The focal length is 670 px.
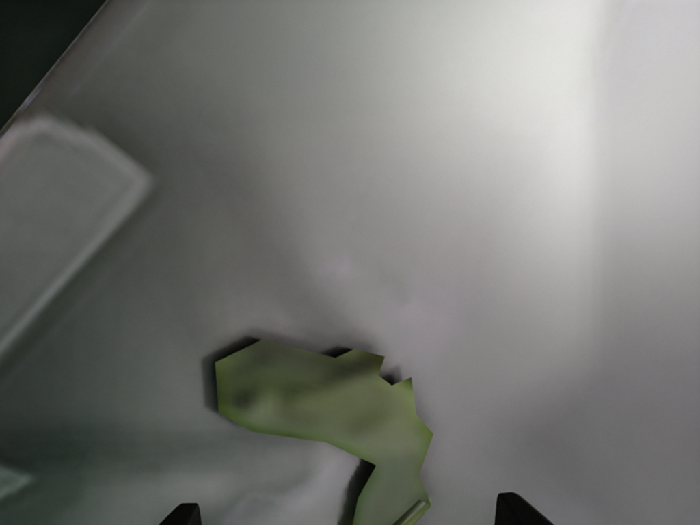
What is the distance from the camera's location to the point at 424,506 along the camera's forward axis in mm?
144

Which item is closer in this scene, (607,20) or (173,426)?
(607,20)

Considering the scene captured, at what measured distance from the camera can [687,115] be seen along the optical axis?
0.367 feet

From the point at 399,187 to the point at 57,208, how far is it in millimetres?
56

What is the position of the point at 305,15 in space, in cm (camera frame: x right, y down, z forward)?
(-0.7, -3.6, 9.8)

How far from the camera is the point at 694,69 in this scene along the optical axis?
0.355ft

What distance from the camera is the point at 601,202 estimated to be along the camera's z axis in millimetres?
118

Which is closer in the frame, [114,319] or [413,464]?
[114,319]

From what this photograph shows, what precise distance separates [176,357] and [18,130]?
47 millimetres

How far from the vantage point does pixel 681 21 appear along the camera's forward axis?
0.342 ft

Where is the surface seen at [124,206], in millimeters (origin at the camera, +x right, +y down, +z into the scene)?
(-37, -9, 108)

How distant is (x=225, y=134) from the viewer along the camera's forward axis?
10.4cm

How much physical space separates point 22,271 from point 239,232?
0.120 feet

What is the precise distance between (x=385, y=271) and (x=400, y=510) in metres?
0.057

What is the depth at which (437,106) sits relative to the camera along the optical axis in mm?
106

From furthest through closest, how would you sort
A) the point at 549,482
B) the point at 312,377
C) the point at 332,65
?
the point at 549,482
the point at 312,377
the point at 332,65

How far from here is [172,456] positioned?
134mm

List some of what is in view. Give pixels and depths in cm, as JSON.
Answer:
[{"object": "leaf scrap", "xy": [370, 431], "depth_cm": 13.2}]
